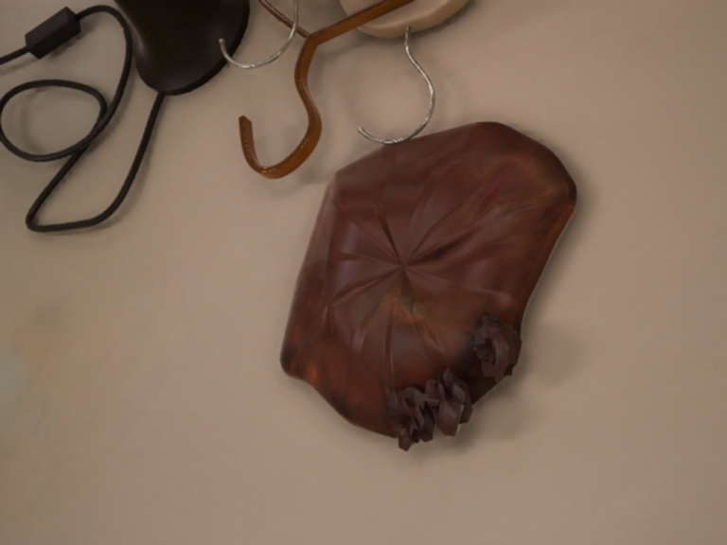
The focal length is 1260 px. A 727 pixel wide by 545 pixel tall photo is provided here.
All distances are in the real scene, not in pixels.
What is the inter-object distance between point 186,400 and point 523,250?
22.0cm

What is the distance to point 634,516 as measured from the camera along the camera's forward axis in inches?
21.06

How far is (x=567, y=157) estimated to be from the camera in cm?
62.5

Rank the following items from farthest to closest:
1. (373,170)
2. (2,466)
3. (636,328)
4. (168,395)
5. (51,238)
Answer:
(51,238) > (2,466) > (168,395) > (373,170) > (636,328)

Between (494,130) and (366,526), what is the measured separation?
20.8cm

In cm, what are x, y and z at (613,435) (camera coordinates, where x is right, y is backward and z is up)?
(11.0, -55.4, -7.2)

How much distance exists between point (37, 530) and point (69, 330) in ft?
0.41

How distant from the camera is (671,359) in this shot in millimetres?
553

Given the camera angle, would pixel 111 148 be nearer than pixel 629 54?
No

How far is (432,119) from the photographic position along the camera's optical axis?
683 mm

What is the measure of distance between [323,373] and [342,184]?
0.320ft

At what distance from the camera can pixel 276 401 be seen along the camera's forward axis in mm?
666

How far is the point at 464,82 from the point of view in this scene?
0.68 m

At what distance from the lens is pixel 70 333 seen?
77.6 cm

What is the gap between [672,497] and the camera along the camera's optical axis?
1.736 feet

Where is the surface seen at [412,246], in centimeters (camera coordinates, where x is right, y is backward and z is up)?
(2.4, -61.1, 1.3)

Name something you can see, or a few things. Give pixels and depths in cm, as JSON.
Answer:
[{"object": "brown leather pouch", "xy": [423, 300], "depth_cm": 60.7}, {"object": "black lamp cord", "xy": [107, 114], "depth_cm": 82.8}, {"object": "brown hanger", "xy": [310, 44], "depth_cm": 72.4}, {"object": "pale wooden hanger", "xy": [423, 15], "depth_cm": 69.4}]

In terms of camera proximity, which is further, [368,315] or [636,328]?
[368,315]
